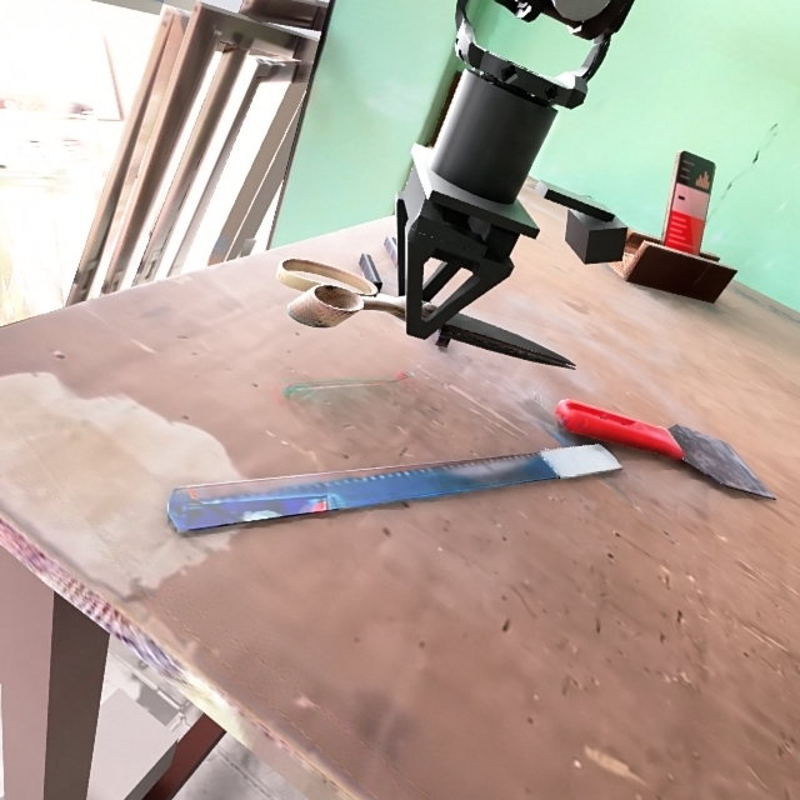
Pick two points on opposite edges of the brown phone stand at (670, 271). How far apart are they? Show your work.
True size ≈ 6.3 cm
Opposite edges: (665, 290), (677, 250)
Size in the image = √((677 − 665)² + (290 − 250)²) = 42 px
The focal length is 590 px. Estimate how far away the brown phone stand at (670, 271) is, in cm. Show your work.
Depth = focal length × true size / size in the image = 590 × 6.3 / 42 = 88.5 cm
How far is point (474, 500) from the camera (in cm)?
34.3
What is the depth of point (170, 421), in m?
0.307
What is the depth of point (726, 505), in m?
0.443
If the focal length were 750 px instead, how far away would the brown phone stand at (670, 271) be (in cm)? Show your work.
Depth = focal length × true size / size in the image = 750 × 6.3 / 42 = 112.5 cm
